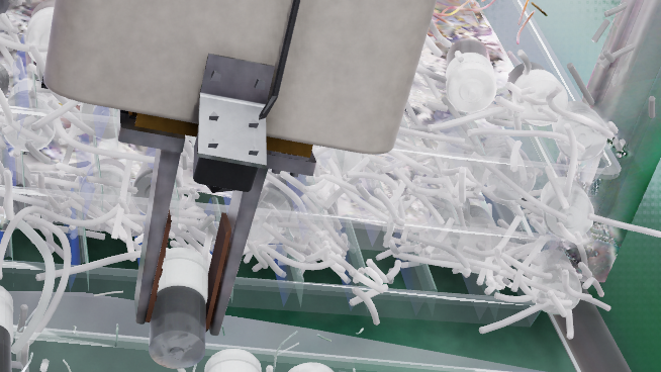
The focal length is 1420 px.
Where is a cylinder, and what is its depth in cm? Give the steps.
Location: (185, 316)
Opposite edges: (175, 368), (182, 247)
Apparent size = sqrt((182 - 175)^2 + (368 - 247)^2) = 121 px
Physical size ≈ 5.6 cm
Distance from the camera = focal length * physical size / apparent size = 1420 * 5.6 / 121 = 65.7 cm
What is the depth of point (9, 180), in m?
0.660
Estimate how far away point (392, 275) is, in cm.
73.6
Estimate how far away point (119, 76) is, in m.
0.565
